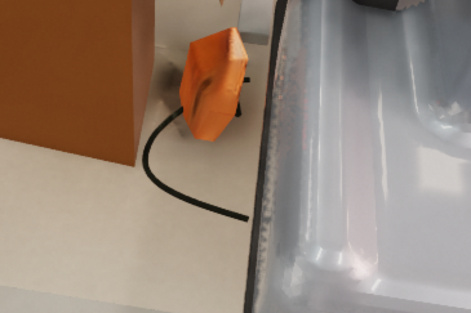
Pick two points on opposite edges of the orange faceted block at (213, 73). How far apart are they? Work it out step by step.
Real span ≈ 20.0 cm
Edges: (199, 139), (223, 29)
Span in pixels = √((223 − 199)² + (139 − 29)²) = 113 px
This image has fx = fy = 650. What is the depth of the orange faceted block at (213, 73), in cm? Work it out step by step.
Distance = focal length × real span ÷ span in pixels = 650 × 20.0 ÷ 113 = 115.0 cm
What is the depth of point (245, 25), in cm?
135.2
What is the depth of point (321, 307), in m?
0.608
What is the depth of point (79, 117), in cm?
105.4
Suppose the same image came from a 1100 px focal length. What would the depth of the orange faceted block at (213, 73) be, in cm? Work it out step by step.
Distance = focal length × real span ÷ span in pixels = 1100 × 20.0 ÷ 113 = 194.7 cm
